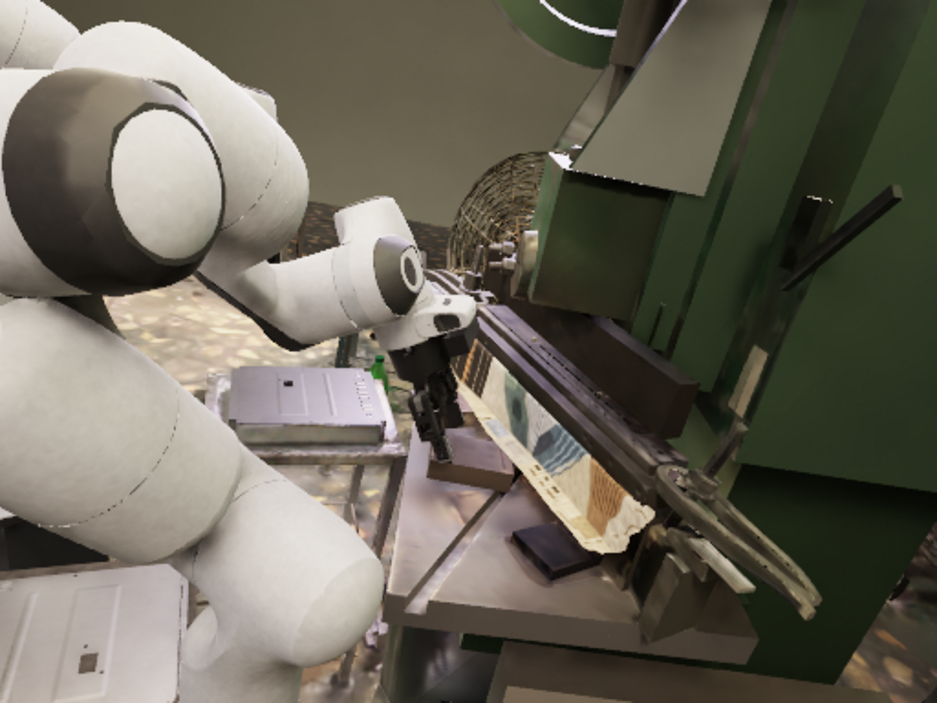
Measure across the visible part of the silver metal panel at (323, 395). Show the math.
Physical size ≈ 29.9 cm
Opposite edges: (230, 393), (378, 397)
Size in the image = √((378 − 230)² + (397 − 393)²) = 148 px
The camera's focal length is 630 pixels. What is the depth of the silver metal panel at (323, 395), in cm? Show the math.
Distance = focal length × physical size / size in the image = 630 × 29.9 / 148 = 127.3 cm
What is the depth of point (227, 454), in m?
0.422
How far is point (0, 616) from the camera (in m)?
0.827
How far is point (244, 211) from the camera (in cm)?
43.5
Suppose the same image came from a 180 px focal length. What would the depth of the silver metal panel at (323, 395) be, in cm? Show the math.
Distance = focal length × physical size / size in the image = 180 × 29.9 / 148 = 36.4 cm
